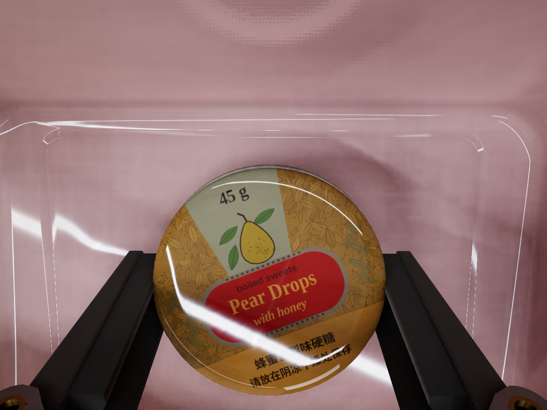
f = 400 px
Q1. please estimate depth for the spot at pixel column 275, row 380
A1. 11.9 centimeters

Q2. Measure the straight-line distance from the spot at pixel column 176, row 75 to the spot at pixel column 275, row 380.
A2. 9.1 centimeters

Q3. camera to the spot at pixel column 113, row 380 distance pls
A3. 8.9 centimeters

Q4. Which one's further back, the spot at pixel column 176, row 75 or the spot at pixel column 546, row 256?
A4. the spot at pixel column 546, row 256

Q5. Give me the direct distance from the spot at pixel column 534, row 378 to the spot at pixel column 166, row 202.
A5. 15.7 centimeters

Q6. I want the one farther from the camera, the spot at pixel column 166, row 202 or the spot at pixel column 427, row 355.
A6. the spot at pixel column 166, row 202

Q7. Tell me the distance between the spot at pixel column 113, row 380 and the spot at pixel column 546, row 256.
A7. 14.9 centimeters

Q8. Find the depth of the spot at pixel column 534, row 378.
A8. 15.3 centimeters

